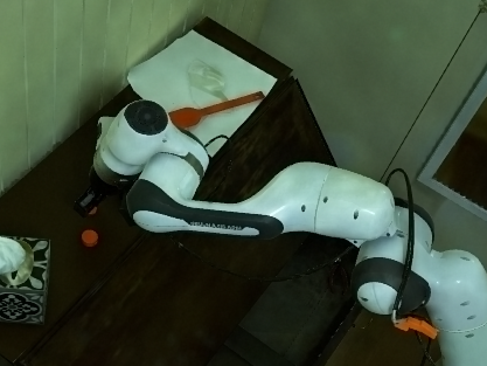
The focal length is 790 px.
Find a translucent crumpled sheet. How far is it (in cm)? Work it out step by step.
Position in the image: (202, 75)
Edges: (190, 86), (224, 79)
Span in the image = √((224 − 190)² + (86 − 79)²) = 35 px
Physical span ≈ 8.6 cm
Distance from the camera = focal length × physical span ÷ span in the image = 790 × 8.6 ÷ 35 = 194.1 cm
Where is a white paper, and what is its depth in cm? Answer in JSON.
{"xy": [151, 77], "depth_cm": 182.8}
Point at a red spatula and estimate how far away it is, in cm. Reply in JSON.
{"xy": [186, 115], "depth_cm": 177.2}
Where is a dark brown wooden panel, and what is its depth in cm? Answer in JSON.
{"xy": [106, 342], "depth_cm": 154.5}
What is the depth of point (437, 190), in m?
2.407
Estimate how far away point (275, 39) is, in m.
2.515
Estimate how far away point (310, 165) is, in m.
1.248
